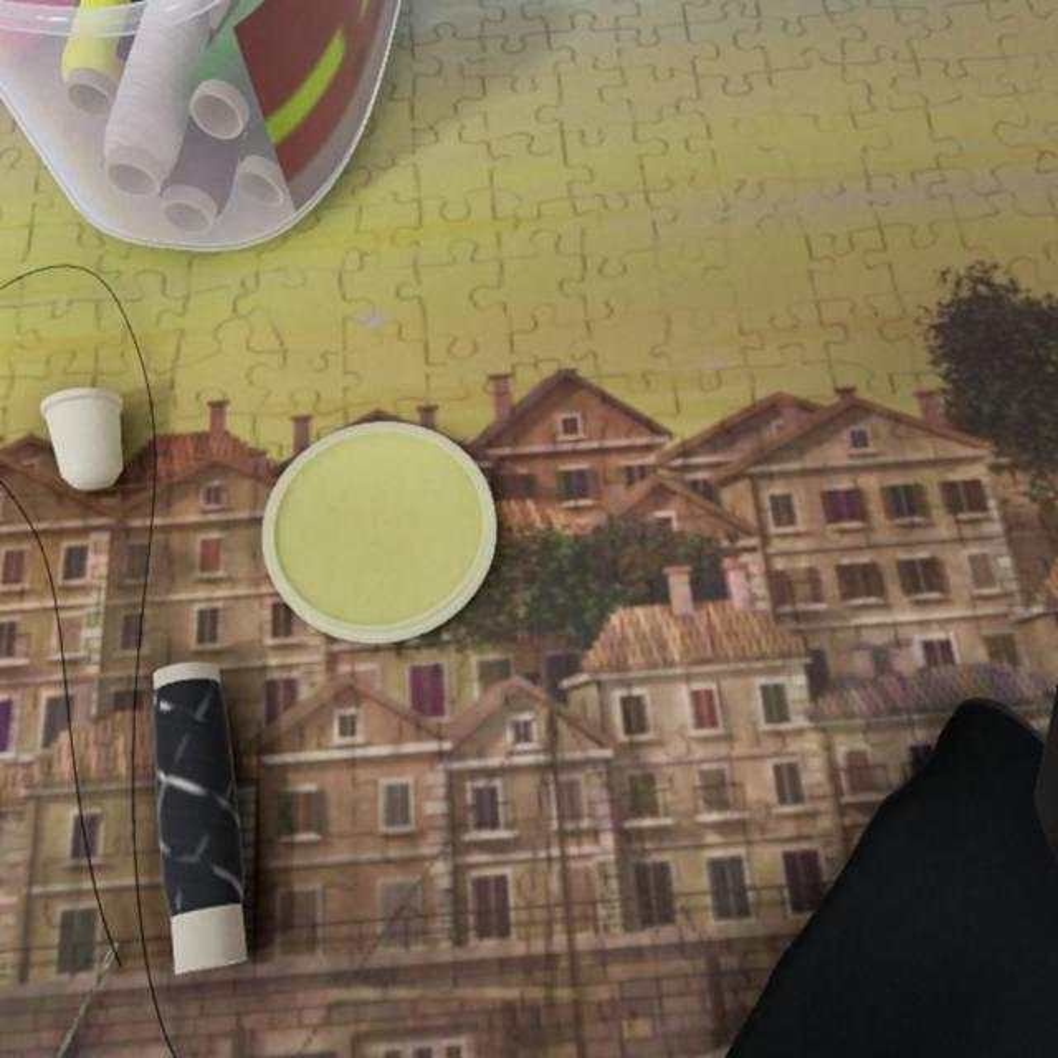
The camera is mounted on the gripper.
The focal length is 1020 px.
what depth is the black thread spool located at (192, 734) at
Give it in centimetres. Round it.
18 centimetres.
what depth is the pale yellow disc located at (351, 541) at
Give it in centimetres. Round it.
20 centimetres.
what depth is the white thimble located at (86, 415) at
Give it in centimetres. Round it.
21 centimetres.
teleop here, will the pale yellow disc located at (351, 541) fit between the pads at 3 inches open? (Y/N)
Y.
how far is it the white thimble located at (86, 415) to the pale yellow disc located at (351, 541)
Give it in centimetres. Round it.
6 centimetres.
